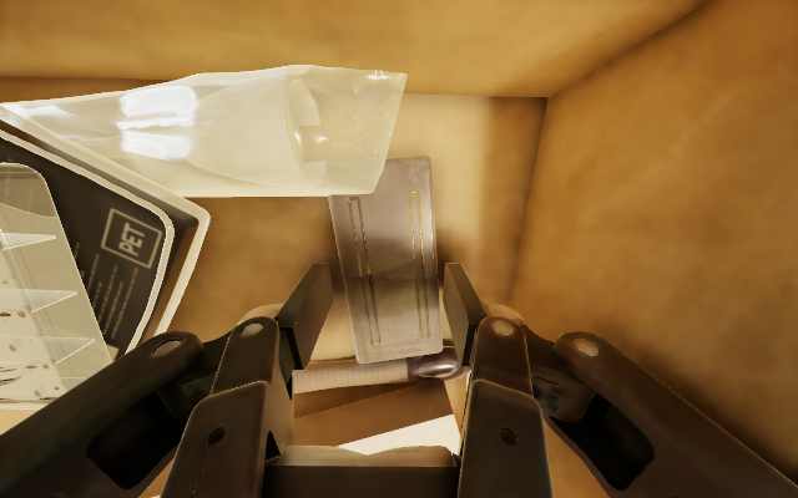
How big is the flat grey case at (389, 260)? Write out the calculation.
True span ≈ 8.6 cm
Edges: (379, 176), (402, 358)
Apparent span = √((402 − 379)² + (358 − 176)²) = 183 px
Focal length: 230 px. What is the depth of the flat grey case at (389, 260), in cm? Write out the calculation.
Depth = focal length × true span ÷ apparent span = 230 × 8.6 ÷ 183 = 10.8 cm
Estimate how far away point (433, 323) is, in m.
0.113
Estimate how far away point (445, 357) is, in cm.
12.2
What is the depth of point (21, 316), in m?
0.068
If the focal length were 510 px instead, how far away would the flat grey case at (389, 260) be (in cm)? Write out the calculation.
Depth = focal length × true span ÷ apparent span = 510 × 8.6 ÷ 183 = 24.0 cm
